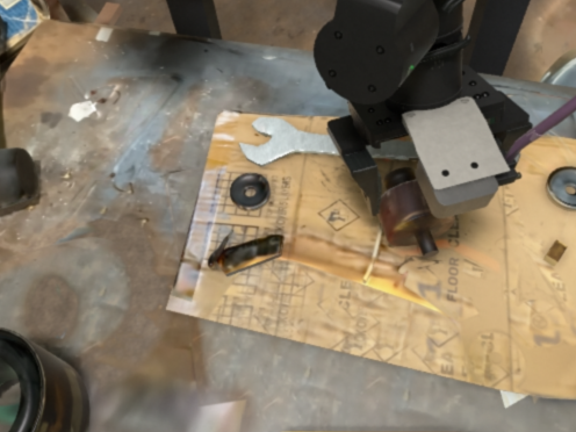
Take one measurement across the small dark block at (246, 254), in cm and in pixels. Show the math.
Physical span ~ 6.5 cm
Edges: (213, 251), (279, 257)
Span in pixels = sqrt((279 - 213)**2 + (257 - 251)**2) = 66 px
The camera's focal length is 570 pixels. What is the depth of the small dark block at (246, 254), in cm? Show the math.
Distance = focal length * physical span / span in pixels = 570 * 6.5 / 66 = 56.1 cm
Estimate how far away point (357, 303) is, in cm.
51.8
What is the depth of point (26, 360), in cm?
44.0
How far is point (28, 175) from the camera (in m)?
0.609
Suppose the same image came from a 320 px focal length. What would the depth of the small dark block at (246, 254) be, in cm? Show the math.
Distance = focal length * physical span / span in pixels = 320 * 6.5 / 66 = 31.5 cm
